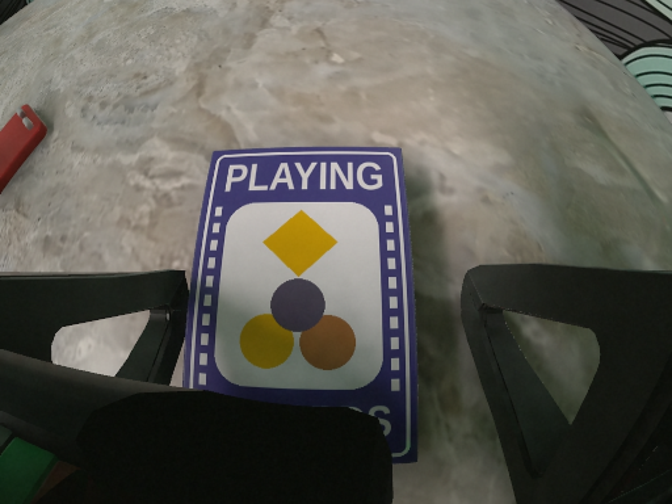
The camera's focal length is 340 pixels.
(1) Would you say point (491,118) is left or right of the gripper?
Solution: right
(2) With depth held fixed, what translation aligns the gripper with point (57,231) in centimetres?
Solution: left by 11.9; up by 1.6
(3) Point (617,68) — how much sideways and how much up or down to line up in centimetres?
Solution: right by 19.9; up by 11.5
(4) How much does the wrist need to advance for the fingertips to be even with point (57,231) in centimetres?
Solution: 2.2
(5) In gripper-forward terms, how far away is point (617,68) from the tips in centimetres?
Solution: 9.9
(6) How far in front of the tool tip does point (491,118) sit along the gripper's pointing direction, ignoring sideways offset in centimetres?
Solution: 5.4
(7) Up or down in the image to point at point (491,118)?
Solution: up
